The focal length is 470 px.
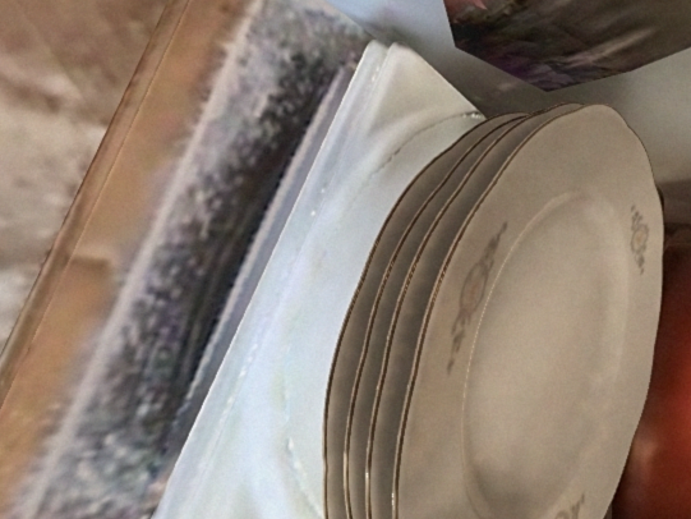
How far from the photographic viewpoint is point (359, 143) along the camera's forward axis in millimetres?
164

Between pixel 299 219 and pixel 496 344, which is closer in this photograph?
pixel 496 344

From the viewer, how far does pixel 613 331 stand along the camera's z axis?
0.200m

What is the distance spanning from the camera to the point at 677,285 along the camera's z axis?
0.235 meters

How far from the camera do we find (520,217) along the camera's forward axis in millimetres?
129

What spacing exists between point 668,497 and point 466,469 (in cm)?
15.2

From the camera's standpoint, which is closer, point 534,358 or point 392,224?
point 392,224

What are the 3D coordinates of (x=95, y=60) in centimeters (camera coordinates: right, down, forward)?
(-8.8, -8.3, 23.2)

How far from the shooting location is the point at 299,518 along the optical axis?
0.186 meters

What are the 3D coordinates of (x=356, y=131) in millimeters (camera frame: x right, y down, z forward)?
(8, -43, 162)

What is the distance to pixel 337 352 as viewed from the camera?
12.8 cm

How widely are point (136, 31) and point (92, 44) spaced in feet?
0.054

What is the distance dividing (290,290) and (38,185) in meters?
0.124

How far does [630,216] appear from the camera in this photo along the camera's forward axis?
0.590 feet

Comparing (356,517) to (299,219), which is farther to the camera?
(299,219)

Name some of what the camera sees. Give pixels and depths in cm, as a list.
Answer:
- white floral plate [561, 341]: 17.5 cm

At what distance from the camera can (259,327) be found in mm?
171

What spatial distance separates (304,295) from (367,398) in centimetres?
5.0
